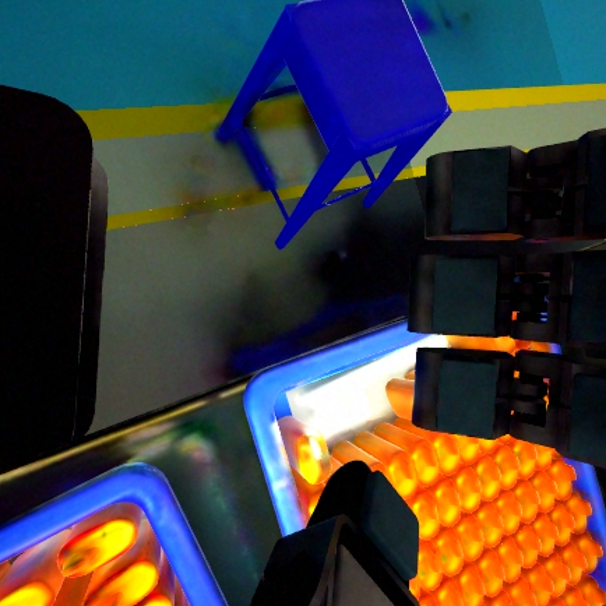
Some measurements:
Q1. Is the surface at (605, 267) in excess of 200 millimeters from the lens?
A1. nope

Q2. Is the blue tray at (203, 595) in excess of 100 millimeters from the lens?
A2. yep

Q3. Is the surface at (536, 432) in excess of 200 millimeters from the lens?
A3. nope

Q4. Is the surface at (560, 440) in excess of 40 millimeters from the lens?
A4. yep

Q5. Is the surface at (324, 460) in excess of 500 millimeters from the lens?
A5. nope

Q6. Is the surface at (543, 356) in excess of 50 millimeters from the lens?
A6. yep

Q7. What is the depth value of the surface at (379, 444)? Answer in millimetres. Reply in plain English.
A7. Maybe 333 millimeters.

